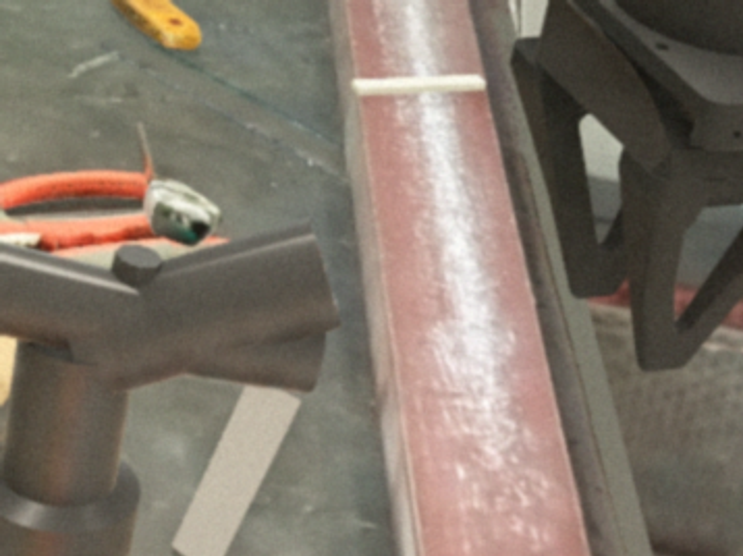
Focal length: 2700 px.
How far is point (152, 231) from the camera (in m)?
0.907
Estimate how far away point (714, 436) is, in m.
1.974
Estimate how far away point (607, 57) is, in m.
0.702
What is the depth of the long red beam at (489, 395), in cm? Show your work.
Physical size ~ 5.6 cm
Opposite edges: (378, 409), (554, 387)
Size in the image = sqrt((554 - 378)**2 + (409 - 387)**2) = 177 px
Depth = focal length * physical size / size in the image = 2700 * 5.6 / 177 = 85.4 cm
